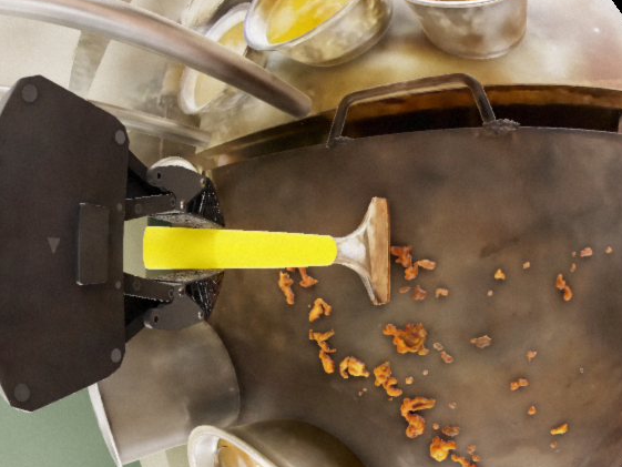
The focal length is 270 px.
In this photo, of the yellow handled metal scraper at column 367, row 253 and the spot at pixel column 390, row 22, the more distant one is the spot at pixel column 390, row 22.
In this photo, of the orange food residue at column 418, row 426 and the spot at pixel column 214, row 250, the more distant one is the orange food residue at column 418, row 426.
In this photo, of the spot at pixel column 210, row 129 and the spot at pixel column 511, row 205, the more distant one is the spot at pixel column 210, row 129.
